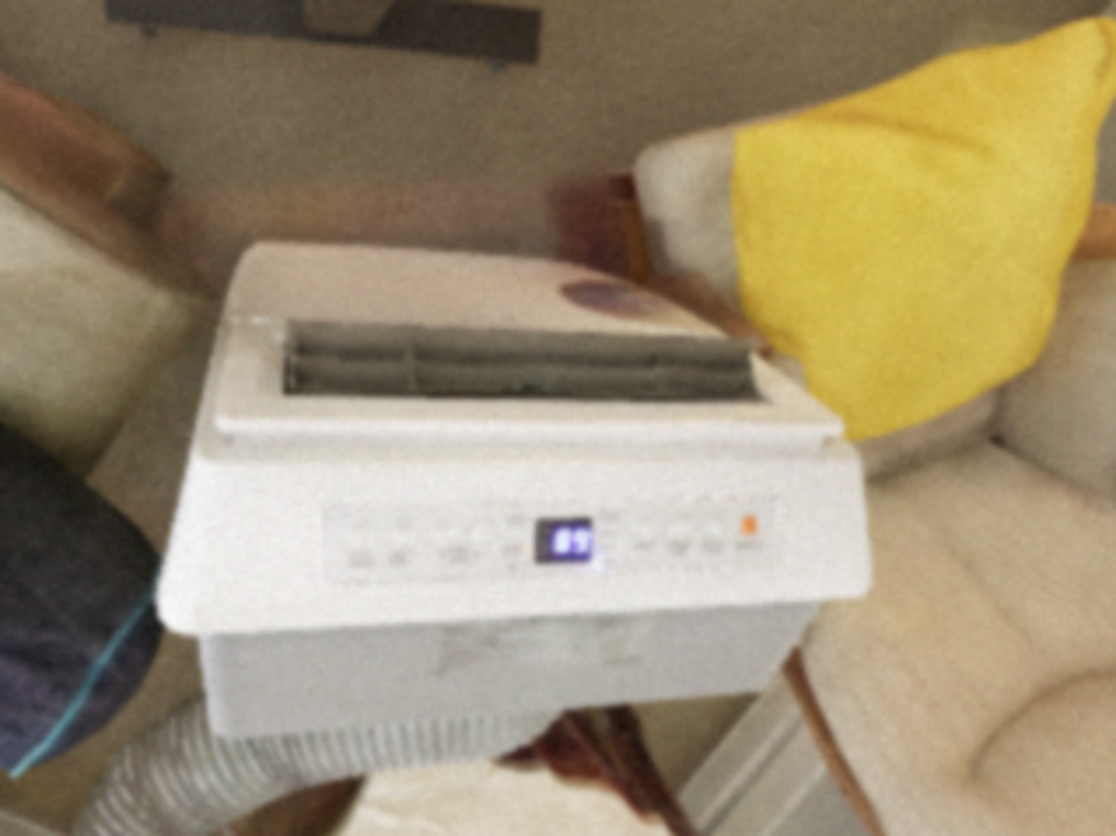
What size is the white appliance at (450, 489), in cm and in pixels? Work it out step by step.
Physical span ≈ 45.7 cm
Edge pixels: (181, 489), (864, 489)
Span in pixels = 864 − 181 = 683 px
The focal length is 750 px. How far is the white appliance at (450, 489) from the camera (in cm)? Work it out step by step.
Depth = focal length × physical span ÷ span in pixels = 750 × 45.7 ÷ 683 = 50.2 cm
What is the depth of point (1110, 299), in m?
0.882
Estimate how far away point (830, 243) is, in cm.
75.9
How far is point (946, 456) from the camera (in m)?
1.050
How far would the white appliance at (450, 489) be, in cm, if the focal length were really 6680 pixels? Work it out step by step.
Depth = focal length × physical span ÷ span in pixels = 6680 × 45.7 ÷ 683 = 447.0 cm
